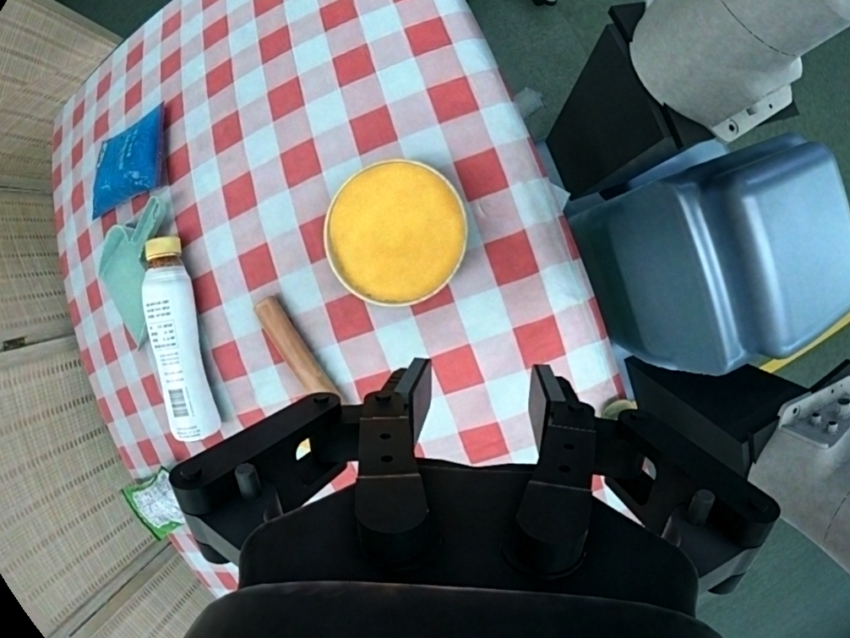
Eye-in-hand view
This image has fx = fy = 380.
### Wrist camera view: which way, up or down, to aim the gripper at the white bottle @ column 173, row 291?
up

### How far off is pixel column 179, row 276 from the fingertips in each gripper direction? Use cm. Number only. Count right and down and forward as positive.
(-31.3, -2.6, 15.6)

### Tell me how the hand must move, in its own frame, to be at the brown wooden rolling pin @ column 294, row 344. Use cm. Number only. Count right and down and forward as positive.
(-17.7, 4.1, 16.5)

